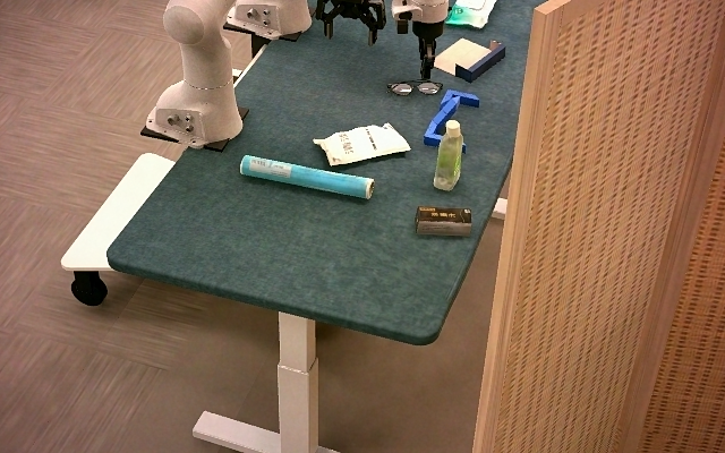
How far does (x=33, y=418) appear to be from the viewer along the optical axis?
3045mm

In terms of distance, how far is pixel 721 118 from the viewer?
5.955 ft

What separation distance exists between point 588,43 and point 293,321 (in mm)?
1322

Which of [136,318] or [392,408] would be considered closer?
[392,408]

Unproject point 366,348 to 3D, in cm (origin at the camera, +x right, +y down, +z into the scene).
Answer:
(1.1, 33.7, 326.0)

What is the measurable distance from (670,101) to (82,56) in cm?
304.5

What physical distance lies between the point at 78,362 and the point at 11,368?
0.176 m

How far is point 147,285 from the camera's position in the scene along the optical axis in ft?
11.236

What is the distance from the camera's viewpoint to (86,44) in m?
4.385

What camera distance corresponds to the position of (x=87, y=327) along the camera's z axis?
329.2 cm

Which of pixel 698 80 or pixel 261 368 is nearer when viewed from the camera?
pixel 698 80

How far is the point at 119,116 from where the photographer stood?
4051 millimetres

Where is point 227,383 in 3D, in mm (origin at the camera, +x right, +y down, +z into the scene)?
(-362, 419, 3151)

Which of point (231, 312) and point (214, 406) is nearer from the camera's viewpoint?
point (214, 406)

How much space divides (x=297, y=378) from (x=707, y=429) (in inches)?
36.67

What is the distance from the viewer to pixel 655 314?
2.072 metres

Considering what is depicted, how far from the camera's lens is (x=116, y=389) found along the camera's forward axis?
10.258ft

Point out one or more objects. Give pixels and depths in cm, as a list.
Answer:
- blue snake puzzle (452, 95): 285.6 cm
- clear bottle (445, 173): 258.2 cm
- open box (474, 58): 302.0 cm
- white soft pack (343, 144): 268.3 cm
- black box (431, 221): 247.8 cm
- blue plastic wrap roll (342, 184): 256.5 cm
